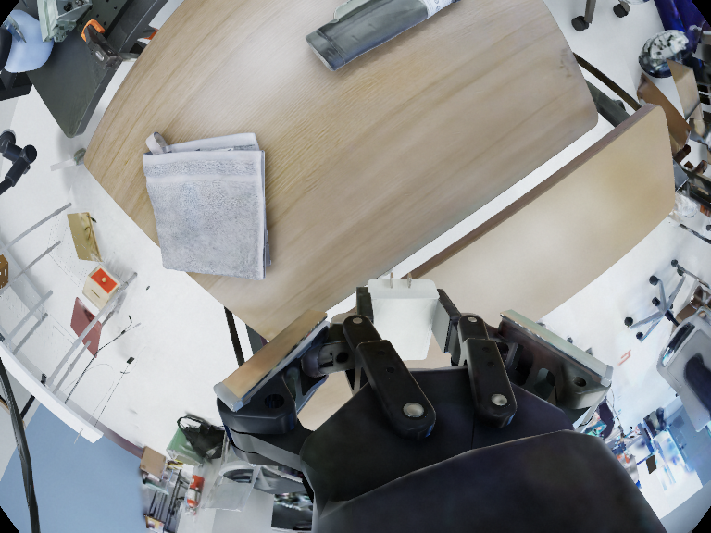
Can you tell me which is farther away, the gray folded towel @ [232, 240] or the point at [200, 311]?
The point at [200, 311]
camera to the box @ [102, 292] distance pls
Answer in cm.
101.7 centimetres
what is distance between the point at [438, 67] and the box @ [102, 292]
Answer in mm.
1514 millimetres
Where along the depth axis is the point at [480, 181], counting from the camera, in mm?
338 millimetres
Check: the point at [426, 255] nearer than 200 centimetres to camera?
Yes
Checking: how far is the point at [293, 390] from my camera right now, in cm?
10.0 centimetres
